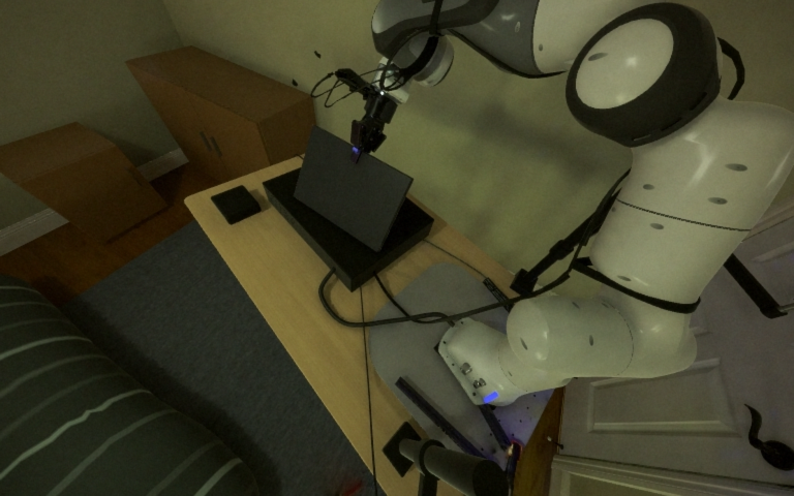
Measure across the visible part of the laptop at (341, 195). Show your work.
Actual span: about 23.1 cm
Edges: (328, 220), (365, 152)
Span in pixels = sqrt((365 - 328)^2 + (220 - 152)^2) = 77 px
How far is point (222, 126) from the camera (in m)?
1.500
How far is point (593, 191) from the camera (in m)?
1.182
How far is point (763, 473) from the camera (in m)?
0.642
